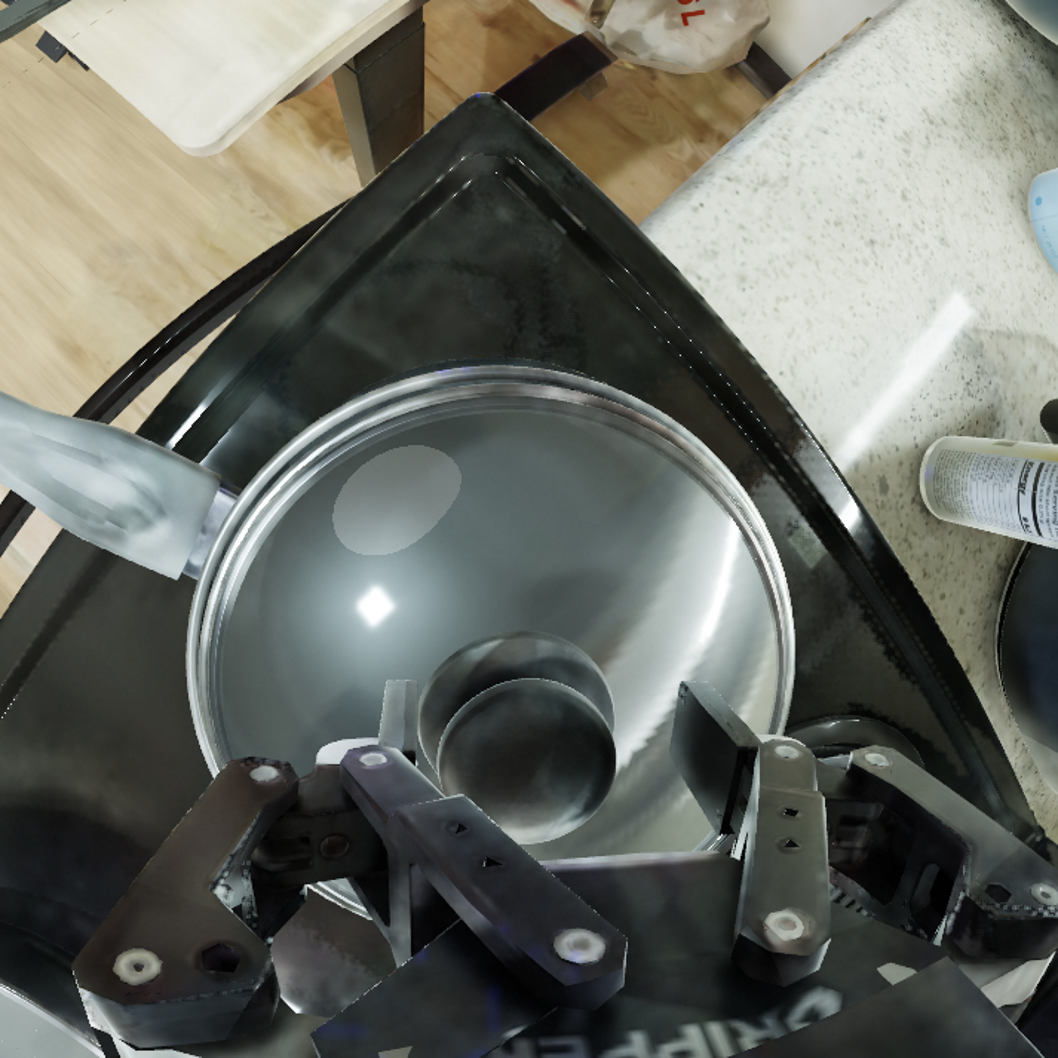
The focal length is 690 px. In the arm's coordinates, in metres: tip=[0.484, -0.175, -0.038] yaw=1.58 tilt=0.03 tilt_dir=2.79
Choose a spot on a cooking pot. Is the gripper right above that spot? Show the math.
Cooking pot: pixel (51, 460)
Where the gripper would land: (534, 684)
Gap right in the image ~ -0.144 m
Gap up in the image ~ 0.060 m
Image right, in the arm's axes = (cos(yaw), sin(yaw)) = (cos(1.58), sin(1.58)) = (-0.009, 1.000)
Image up, in the arm's axes = (-sin(yaw), cos(yaw)) = (-1.000, -0.009)
Move = gap right * image right + gap up * image up = -0.144 * (-0.009, 1.000) + 0.060 * (-1.000, -0.009) = (-0.059, -0.145) m
Target = tip + move = (0.484, -0.175) + (-0.059, -0.145) = (0.425, -0.320) m
Distance to move = sqrt((-0.059)**2 + (-0.145)**2) = 0.157 m
Lined up (within 0.02 m)? 0.157 >= 0.02, so no
